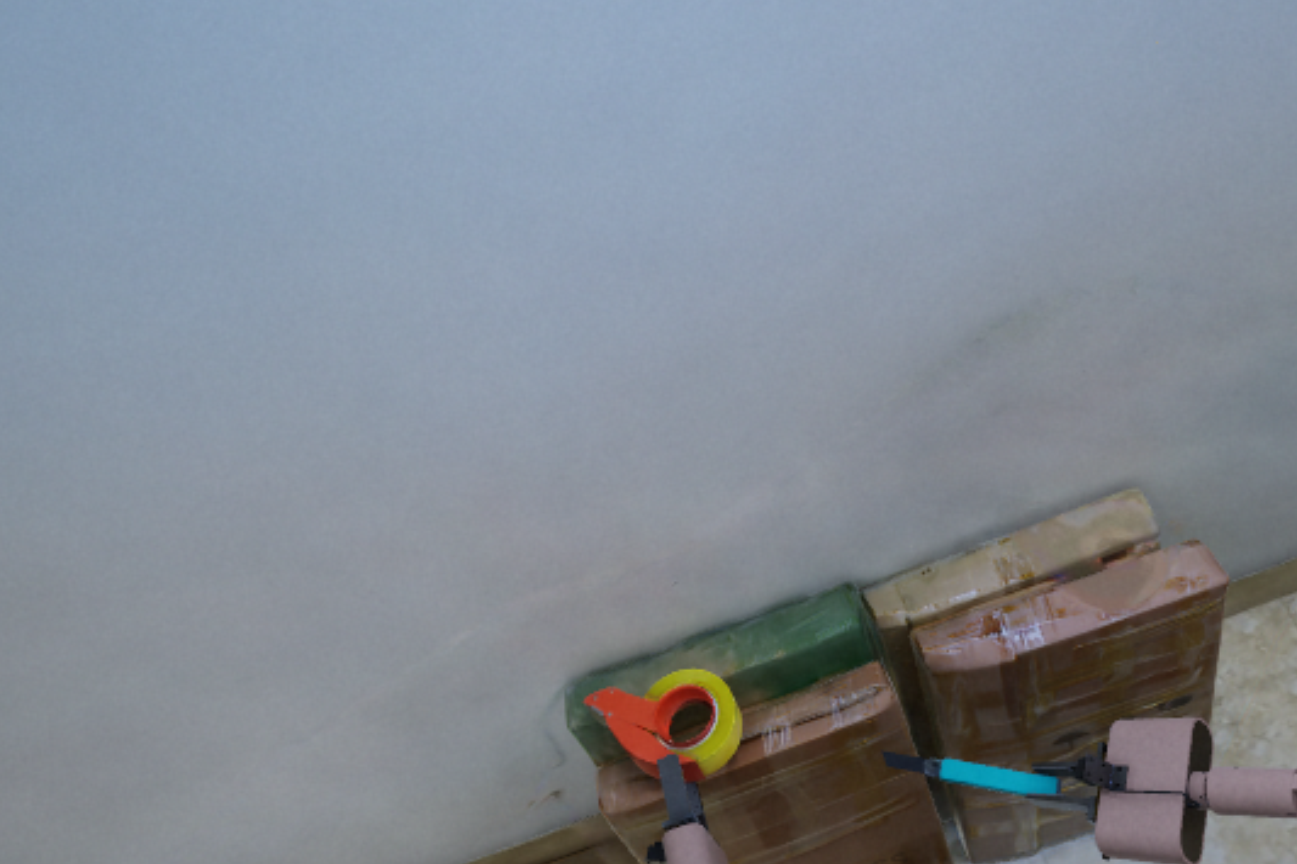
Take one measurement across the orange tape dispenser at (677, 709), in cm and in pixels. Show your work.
Actual span ~ 14.2 cm
Endpoints: (629, 754), (715, 676)
Apparent span = sqrt((715 - 629)**2 + (754 - 676)**2) = 116 px
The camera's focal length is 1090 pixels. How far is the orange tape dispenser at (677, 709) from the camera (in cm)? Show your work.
Depth = focal length * actual span / apparent span = 1090 * 14.2 / 116 = 133.4 cm
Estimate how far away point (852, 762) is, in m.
1.480
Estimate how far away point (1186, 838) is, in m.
1.086
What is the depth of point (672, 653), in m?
1.484
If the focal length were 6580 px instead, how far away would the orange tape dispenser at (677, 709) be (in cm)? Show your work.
Depth = focal length * actual span / apparent span = 6580 * 14.2 / 116 = 805.5 cm
